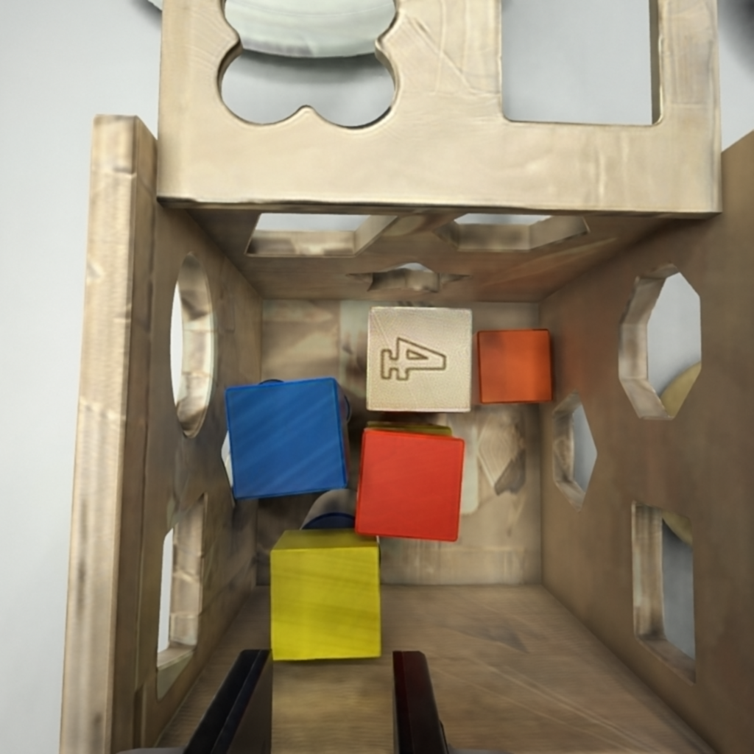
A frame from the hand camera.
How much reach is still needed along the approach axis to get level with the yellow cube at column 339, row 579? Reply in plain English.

Around 47 millimeters forward.

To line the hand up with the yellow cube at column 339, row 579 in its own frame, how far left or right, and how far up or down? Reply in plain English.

The in-plane displacement from the gripper axis to the yellow cube at column 339, row 579 amounts to 2 millimeters to the left and 10 millimeters up.

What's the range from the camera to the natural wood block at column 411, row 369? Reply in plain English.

Maybe 156 millimeters.

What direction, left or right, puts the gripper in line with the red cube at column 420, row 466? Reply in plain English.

Right, I think.

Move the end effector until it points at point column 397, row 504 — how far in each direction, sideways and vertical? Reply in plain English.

It needs 14 millimeters to the right and 30 millimeters up.

